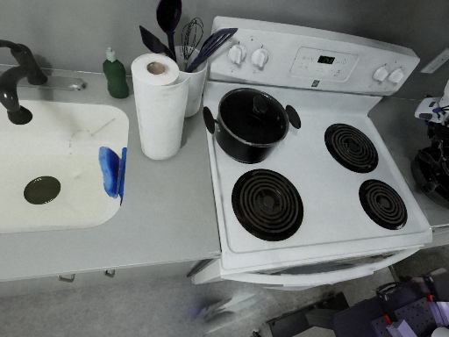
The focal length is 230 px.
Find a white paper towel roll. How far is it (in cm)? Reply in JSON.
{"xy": [167, 107], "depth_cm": 50.4}
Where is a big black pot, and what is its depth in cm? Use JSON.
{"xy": [243, 152], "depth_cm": 68.8}
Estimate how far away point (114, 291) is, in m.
1.267
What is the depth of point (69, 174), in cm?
79.4
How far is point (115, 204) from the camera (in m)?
0.779
